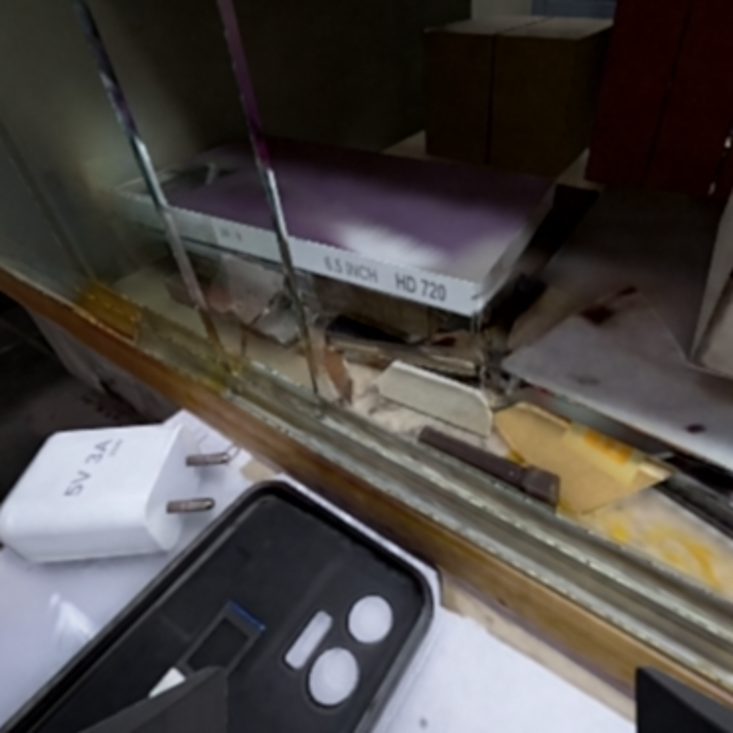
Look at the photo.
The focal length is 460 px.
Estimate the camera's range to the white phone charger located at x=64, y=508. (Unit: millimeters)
173 mm.
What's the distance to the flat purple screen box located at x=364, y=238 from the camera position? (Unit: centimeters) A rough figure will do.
Somewhere near 19 cm.
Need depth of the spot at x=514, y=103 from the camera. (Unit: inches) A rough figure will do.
The camera is 13 in from the spot at x=514, y=103.
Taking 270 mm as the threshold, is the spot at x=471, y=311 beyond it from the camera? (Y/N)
N
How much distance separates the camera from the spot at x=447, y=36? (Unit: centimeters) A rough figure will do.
Its depth is about 33 cm.
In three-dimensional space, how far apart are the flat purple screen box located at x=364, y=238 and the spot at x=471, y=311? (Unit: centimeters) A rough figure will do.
Close to 6 cm.
